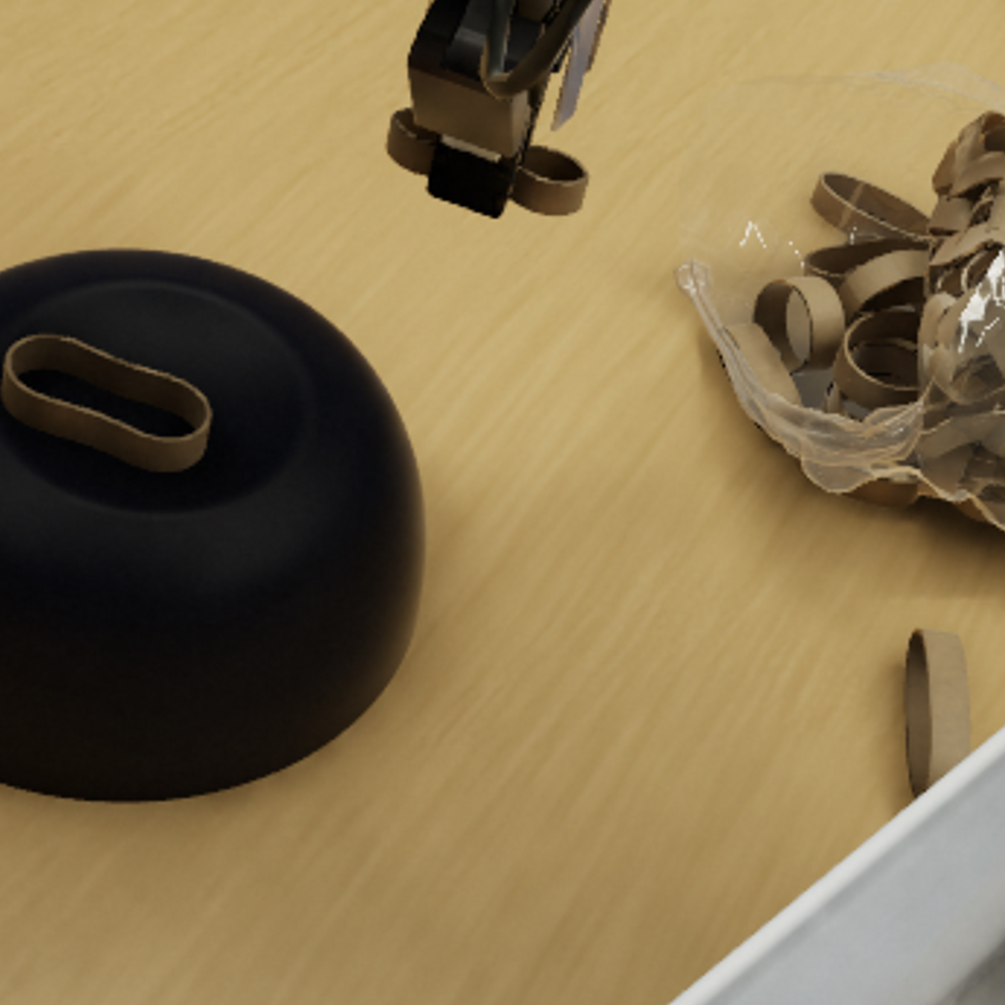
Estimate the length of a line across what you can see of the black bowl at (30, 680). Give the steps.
Actual size ≈ 15.5 cm
Opposite edges: (115, 247), (115, 804)
Apparent size = 804 - 247 = 557 px
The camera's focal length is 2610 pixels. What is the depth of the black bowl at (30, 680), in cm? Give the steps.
Depth = focal length · actual size / apparent size = 2610 · 15.5 / 557 = 72.6 cm
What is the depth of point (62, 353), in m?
0.690
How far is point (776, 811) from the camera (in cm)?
74.4
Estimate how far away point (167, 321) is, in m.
0.720
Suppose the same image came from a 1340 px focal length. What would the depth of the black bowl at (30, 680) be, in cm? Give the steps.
Depth = focal length · actual size / apparent size = 1340 · 15.5 / 557 = 37.3 cm
